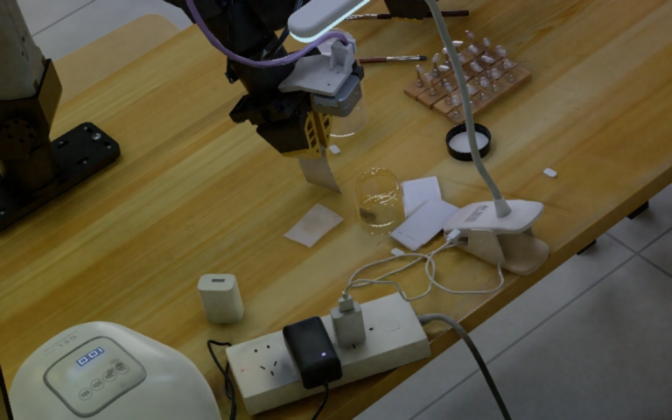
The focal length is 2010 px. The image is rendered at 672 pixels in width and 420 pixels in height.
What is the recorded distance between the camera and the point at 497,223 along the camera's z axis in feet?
6.622

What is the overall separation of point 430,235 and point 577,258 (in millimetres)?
1040

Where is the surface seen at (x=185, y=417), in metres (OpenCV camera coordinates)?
(-0.140, 0.193, 1.873)

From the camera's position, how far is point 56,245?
2.166 metres

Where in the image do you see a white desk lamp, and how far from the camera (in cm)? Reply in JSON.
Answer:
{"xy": [511, 241], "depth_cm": 206.6}

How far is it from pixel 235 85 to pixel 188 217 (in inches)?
8.66

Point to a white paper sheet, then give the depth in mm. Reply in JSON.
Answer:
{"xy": [320, 173], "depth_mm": 2147}

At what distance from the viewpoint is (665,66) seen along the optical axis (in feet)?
7.367

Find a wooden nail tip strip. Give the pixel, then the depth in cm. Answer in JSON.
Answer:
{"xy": [495, 91], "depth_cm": 223.7}

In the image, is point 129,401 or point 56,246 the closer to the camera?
point 129,401

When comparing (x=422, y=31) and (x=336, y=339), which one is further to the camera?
(x=422, y=31)

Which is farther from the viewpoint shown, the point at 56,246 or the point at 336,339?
the point at 56,246

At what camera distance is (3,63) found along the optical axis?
2084 mm

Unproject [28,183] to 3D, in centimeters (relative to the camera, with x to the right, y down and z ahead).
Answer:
(-33.5, -2.9, 219.3)

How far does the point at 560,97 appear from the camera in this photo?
7.318ft

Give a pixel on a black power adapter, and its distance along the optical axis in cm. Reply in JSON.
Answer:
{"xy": [302, 343], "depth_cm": 192.3}

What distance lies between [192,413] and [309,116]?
359 mm

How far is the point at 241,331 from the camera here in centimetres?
203.5

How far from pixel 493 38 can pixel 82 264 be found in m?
0.550

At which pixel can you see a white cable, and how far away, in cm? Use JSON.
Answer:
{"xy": [384, 283], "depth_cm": 190.5}

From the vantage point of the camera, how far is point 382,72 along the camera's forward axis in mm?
2304

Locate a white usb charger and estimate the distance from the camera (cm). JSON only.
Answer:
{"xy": [344, 330], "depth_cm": 194.4}

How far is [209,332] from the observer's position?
2.040 meters
